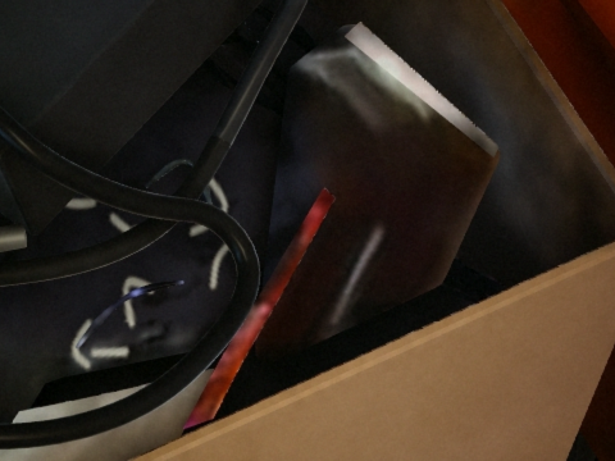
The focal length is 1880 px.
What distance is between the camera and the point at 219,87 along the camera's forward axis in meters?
0.456

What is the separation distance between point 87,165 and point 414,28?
0.142 meters

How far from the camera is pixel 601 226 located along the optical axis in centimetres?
43.3

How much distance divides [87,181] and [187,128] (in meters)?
0.096

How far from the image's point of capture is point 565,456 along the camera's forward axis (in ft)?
1.622

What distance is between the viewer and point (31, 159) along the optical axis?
13.61 inches

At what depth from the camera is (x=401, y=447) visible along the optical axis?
0.440 metres

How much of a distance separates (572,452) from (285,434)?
0.352 metres

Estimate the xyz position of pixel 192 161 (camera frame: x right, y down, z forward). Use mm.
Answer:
(-27, -16, 438)

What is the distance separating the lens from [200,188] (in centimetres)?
38.3

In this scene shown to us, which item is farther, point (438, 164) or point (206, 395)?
point (438, 164)

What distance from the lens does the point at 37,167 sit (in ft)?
1.138

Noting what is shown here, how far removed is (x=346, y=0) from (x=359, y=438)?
149 mm

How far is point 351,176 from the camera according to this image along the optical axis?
0.432 meters

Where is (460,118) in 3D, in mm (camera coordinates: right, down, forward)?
(36, -26, 442)

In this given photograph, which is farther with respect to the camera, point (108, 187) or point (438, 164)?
point (438, 164)

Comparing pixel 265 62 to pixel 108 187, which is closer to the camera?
pixel 108 187
